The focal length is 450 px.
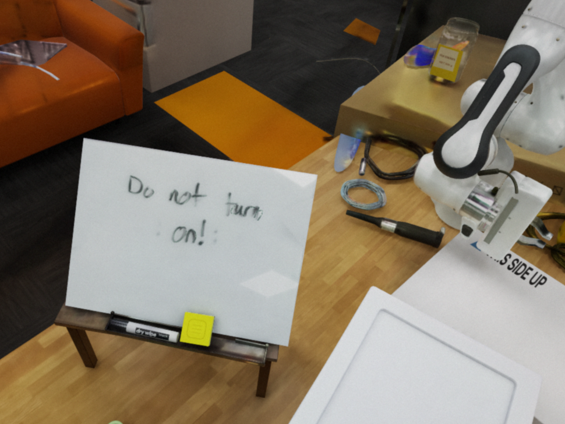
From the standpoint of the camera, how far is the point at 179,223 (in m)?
0.77

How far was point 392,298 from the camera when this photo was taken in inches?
29.52

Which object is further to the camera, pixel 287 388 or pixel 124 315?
pixel 287 388

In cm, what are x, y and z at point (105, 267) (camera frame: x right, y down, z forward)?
(-31.1, 9.7, 77.7)

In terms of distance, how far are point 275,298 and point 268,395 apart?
27.3 cm

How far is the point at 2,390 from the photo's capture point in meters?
0.87

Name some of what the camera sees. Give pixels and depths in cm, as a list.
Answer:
- yellow eraser (200, 334): 75.6 cm
- white board (177, 234): 76.8 cm

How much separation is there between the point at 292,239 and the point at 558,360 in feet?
1.97

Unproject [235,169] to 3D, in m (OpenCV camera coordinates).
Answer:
(-0.080, -0.071, 0.755)

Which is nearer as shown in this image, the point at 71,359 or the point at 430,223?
the point at 71,359

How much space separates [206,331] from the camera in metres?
0.76

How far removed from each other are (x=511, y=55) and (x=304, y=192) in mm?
455

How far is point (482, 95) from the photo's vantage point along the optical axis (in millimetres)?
865

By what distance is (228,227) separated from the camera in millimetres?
765

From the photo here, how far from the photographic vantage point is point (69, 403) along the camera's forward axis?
0.87 meters

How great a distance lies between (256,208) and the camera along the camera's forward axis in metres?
0.76

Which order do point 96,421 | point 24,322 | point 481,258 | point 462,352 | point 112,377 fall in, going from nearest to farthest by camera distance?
point 462,352 < point 96,421 < point 112,377 < point 481,258 < point 24,322

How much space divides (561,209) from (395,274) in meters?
0.61
